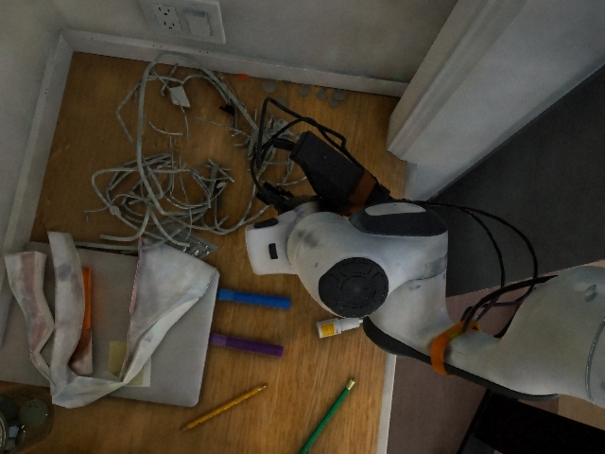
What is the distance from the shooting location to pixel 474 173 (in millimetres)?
1102

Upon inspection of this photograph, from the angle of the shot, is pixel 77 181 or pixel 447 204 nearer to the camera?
pixel 447 204

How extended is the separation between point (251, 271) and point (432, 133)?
1.183 feet

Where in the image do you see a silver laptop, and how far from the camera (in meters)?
[162,377], 0.869 meters

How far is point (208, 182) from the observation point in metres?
0.941

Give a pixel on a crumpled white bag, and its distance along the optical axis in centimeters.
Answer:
(176,291), 87.2 centimeters

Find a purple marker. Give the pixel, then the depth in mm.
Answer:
(272, 350), 883 mm

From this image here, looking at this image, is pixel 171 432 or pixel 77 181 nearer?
pixel 171 432

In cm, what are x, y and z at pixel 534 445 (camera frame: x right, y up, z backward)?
(49.9, -47.1, -119.9)

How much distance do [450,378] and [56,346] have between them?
3.829 ft

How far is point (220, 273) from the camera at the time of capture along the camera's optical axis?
3.008ft

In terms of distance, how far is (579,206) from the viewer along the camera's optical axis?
68.8 centimetres

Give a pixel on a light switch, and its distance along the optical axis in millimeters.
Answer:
(198, 18), 794 millimeters

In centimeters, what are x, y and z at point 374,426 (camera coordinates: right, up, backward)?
(11.6, -31.8, -89.0)

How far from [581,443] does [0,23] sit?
119.8 cm

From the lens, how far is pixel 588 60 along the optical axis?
1.831ft

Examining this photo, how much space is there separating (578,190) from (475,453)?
40.99 inches

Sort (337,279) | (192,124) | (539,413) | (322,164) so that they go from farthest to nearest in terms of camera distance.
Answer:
1. (539,413)
2. (192,124)
3. (322,164)
4. (337,279)

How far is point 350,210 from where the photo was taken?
72.8cm

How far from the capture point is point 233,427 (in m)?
0.879

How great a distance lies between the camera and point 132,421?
0.873m
